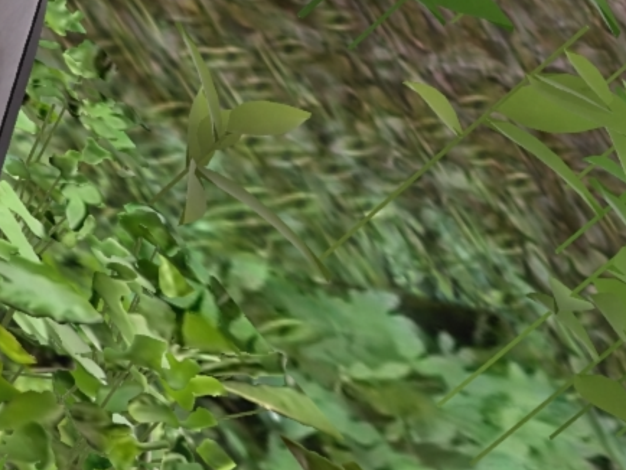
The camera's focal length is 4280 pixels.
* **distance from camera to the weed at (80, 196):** 6.3 feet
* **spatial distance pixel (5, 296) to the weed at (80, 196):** 0.4 feet
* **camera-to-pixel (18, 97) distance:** 4.9 feet
